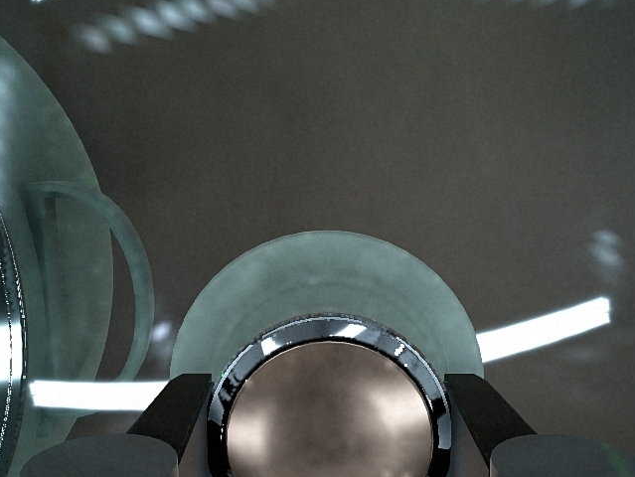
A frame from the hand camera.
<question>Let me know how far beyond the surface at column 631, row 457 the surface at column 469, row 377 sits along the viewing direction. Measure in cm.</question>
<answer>~4.0 cm.</answer>
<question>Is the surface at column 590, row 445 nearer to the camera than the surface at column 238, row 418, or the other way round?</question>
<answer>The surface at column 590, row 445.</answer>
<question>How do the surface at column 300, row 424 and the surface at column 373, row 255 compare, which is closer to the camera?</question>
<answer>The surface at column 300, row 424.</answer>
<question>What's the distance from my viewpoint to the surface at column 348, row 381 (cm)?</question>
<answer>~11.8 cm.</answer>
